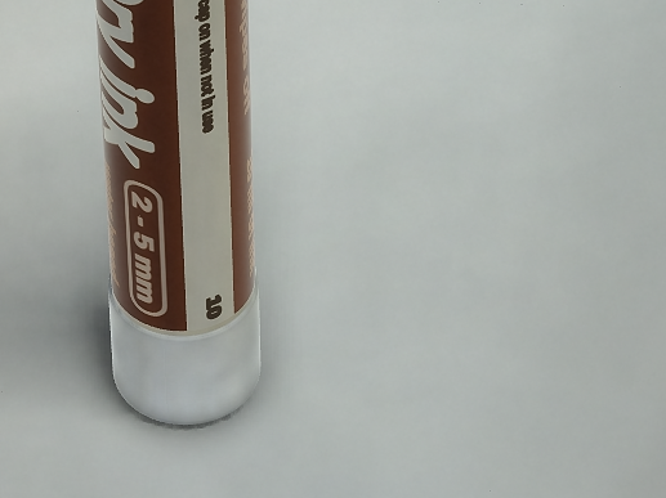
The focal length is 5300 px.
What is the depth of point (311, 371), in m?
0.643
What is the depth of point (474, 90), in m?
0.674
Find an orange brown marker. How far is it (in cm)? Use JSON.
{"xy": [162, 188], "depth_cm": 60.6}
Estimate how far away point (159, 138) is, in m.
0.600
